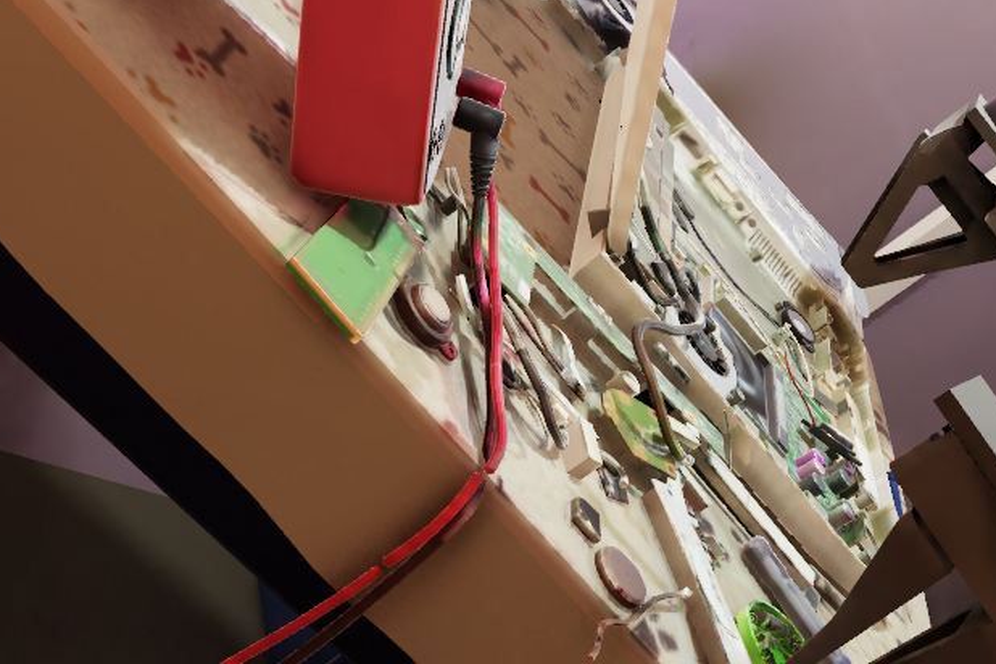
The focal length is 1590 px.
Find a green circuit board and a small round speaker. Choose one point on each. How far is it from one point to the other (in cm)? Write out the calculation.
Green circuit board: pixel (369, 242), depth: about 45.8 cm
Small round speaker: pixel (418, 305), depth: about 45.4 cm
Difference in the image plane: about 2.3 cm
Depth difference = 45.8 - 45.4 = 0.4 cm
Distance = sqrt(difference in the image plane^2 + depth difference^2) = sqrt(2.3^2 + 0.4^2) = 2.3 cm
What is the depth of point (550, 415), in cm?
47.0
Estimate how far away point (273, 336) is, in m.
0.433
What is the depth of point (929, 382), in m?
1.951
